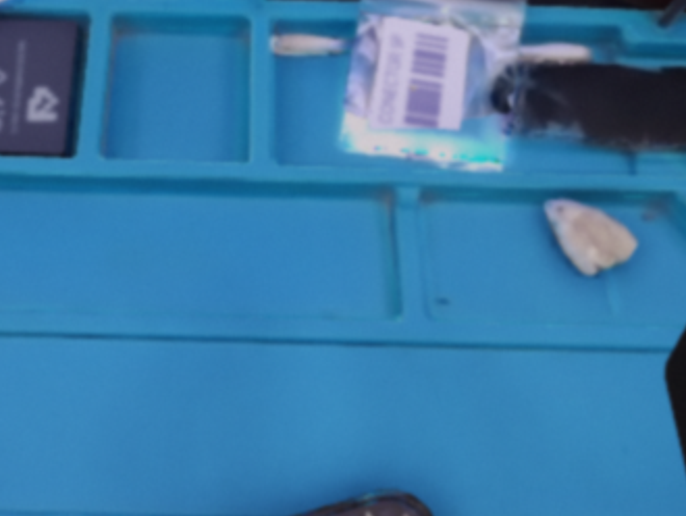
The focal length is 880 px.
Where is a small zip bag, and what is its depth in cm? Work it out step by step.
Pixel: (443, 5)
Edge pixels: (355, 31), (517, 57)
Span in the image = sqrt((517 - 355)**2 + (57 - 31)**2) = 164 px
Physical span ~ 4.2 cm
Distance = focal length * physical span / span in the image = 880 * 4.2 / 164 = 22.5 cm
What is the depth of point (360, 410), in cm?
19.2
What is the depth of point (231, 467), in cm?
18.7
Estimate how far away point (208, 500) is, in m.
0.184
